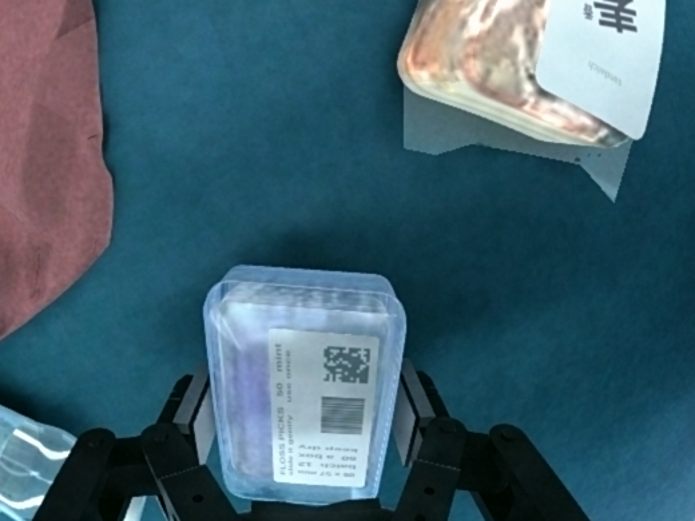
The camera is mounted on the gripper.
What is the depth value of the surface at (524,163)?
0.169 m
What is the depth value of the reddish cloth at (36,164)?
0.126 m
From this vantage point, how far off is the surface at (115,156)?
0.145 m
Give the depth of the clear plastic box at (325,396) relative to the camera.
0.134 m
